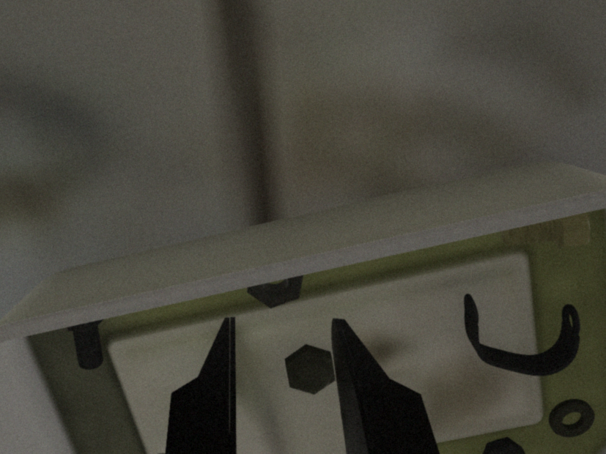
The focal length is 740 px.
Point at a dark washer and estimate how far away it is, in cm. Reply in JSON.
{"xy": [577, 407], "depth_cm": 21.6}
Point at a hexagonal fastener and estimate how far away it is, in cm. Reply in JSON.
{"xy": [306, 376], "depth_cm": 20.1}
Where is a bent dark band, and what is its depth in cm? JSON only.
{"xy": [531, 365], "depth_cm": 20.3}
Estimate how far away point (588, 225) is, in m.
0.183
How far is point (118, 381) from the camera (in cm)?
21.4
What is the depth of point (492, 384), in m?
0.212
